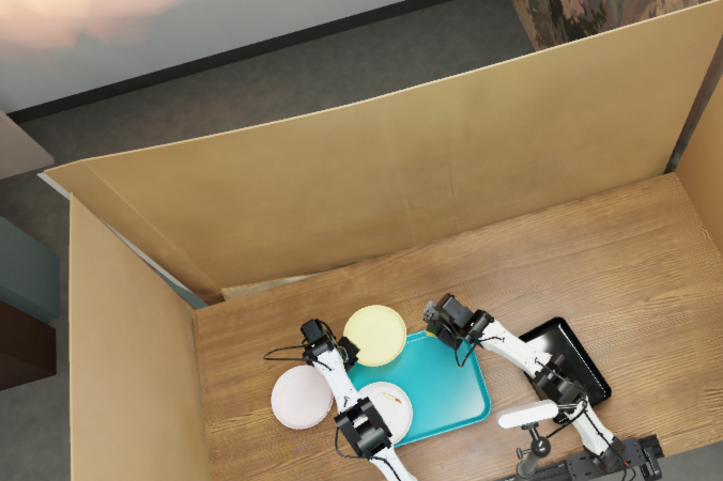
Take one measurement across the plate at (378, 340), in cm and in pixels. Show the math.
Actual size ≈ 17.9 cm
Edges: (363, 308), (390, 361)
Size in pixels = √((390 - 363)² + (361 - 308)²) = 59 px
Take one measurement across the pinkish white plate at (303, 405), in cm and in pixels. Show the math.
Actual size ≈ 17.7 cm
Edges: (280, 377), (321, 418)
Size in pixels = √((321 - 280)² + (418 - 377)²) = 58 px
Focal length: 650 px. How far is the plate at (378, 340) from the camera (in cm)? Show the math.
Depth = focal length × actual size / size in pixels = 650 × 17.9 / 59 = 197.2 cm
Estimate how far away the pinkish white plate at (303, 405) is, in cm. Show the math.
Depth = focal length × actual size / size in pixels = 650 × 17.7 / 58 = 198.4 cm
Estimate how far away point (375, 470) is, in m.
1.797
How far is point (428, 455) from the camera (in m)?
1.798
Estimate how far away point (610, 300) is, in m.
1.929
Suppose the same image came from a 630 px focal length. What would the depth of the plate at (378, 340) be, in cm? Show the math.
Depth = focal length × actual size / size in pixels = 630 × 17.9 / 59 = 191.1 cm
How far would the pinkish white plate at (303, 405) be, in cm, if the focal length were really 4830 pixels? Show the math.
Depth = focal length × actual size / size in pixels = 4830 × 17.7 / 58 = 1474.0 cm
